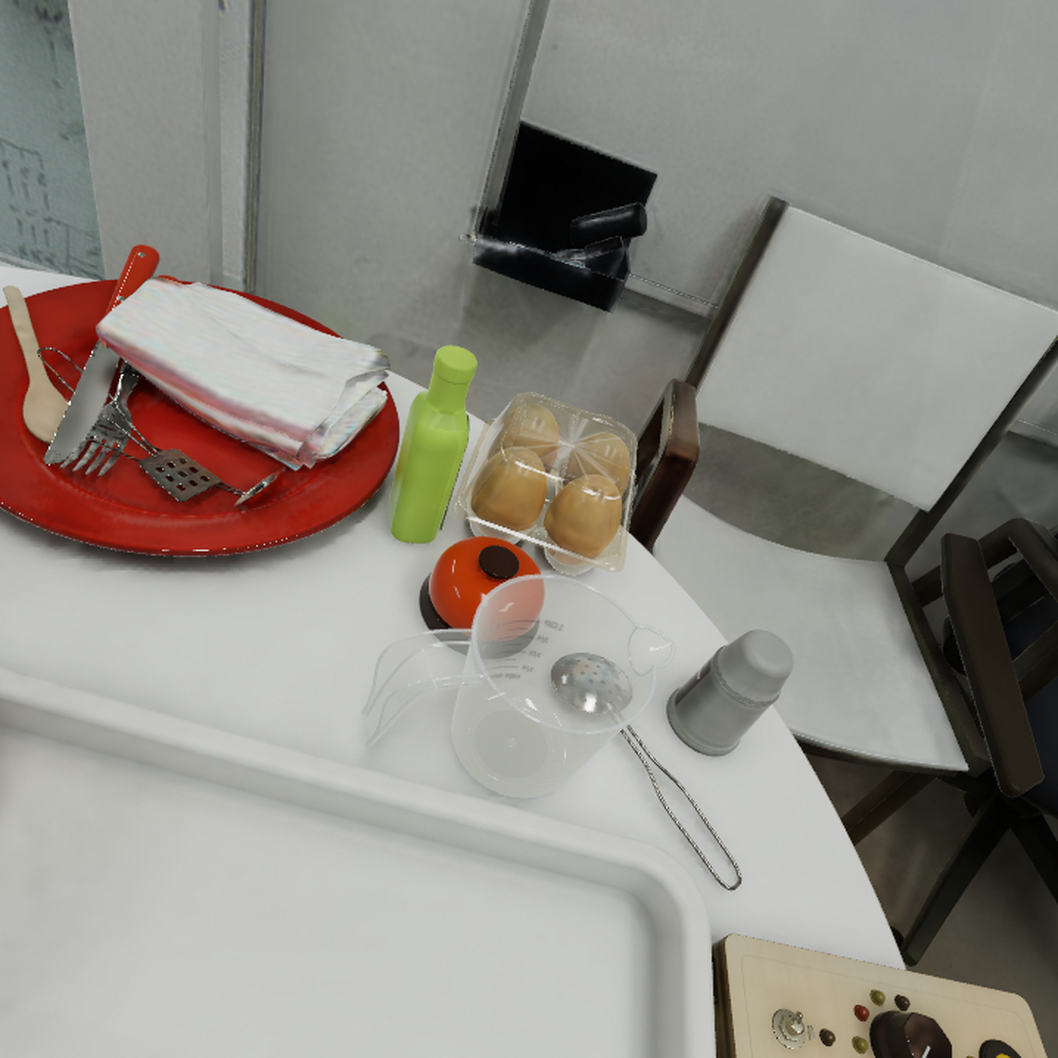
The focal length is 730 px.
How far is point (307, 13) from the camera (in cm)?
96.2
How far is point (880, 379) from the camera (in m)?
1.061
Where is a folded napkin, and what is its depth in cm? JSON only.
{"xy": [246, 347], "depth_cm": 46.2}
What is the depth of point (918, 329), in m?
1.022
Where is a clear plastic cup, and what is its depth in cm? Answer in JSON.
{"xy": [541, 659], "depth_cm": 37.4}
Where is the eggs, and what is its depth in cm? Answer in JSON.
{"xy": [510, 478], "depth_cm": 41.0}
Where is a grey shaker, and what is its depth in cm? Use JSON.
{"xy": [694, 709], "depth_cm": 39.0}
